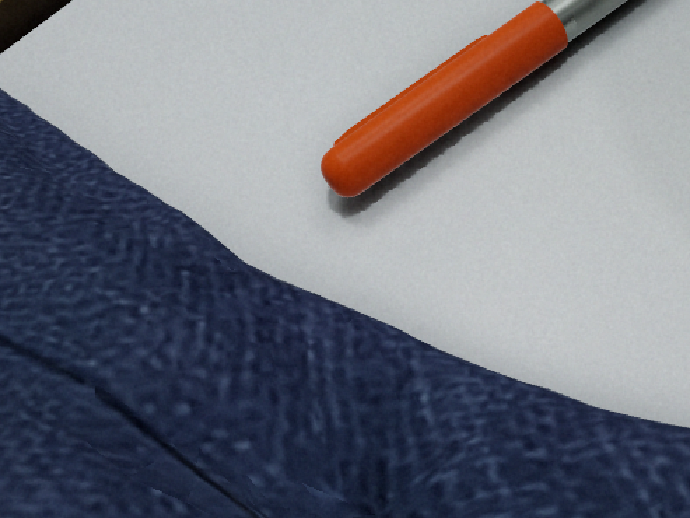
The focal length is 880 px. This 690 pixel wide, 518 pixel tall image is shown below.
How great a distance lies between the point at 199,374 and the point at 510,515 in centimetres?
5.9

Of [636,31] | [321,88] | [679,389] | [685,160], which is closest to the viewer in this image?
[679,389]

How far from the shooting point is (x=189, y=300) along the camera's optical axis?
169 mm

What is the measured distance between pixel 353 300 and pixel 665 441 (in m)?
0.076

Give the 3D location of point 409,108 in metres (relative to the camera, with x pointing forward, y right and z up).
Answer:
(0.197, 0.014, 0.034)

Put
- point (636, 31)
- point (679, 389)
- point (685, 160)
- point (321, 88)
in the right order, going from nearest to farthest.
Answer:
point (679, 389)
point (685, 160)
point (636, 31)
point (321, 88)

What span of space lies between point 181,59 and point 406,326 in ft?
0.397

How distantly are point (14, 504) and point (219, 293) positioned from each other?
58 mm

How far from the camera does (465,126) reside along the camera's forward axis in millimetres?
207

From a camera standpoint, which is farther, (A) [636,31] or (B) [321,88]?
(B) [321,88]

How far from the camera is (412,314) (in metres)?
0.184

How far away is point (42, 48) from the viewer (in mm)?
287

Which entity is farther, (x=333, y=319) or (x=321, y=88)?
(x=321, y=88)

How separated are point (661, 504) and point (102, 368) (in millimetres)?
94

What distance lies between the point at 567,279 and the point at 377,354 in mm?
43

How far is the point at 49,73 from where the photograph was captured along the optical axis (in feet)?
0.912

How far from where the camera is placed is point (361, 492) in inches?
5.85

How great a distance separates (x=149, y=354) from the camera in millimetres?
158

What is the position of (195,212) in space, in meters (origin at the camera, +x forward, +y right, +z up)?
(0.222, -0.038, 0.012)

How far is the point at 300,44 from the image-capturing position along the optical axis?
24.3 cm

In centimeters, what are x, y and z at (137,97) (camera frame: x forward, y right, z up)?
(25.6, -6.1, 4.7)

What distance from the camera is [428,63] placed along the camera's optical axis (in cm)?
22.2

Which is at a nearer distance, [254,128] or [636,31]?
[636,31]
